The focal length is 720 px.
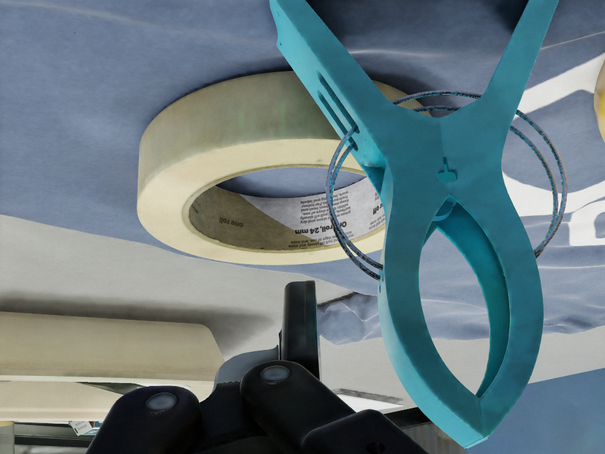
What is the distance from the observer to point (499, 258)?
6.27 inches

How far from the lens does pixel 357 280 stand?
0.411 m

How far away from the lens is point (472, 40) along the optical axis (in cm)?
21.0

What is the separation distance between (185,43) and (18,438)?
96.9 cm

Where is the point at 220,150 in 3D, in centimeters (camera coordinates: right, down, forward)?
(-2.5, -2.3, 21.7)

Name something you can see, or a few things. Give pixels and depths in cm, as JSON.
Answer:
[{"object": "teal clip", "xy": [472, 211], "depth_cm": 16.3}]

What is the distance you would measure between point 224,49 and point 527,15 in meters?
0.085

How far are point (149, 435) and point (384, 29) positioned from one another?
137mm

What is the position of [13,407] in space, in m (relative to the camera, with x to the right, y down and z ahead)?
(-0.217, 0.135, 0.538)

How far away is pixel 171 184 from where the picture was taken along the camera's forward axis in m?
0.236

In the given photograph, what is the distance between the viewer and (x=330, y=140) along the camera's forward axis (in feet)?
0.704

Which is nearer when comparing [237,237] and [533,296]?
[533,296]

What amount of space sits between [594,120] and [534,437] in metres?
0.914

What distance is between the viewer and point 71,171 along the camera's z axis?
27.9 centimetres

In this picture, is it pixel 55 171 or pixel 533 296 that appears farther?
pixel 55 171

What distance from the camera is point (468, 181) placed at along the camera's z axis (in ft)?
0.545

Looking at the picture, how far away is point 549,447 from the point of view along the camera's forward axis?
1062 millimetres

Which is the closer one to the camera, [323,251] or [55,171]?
[55,171]
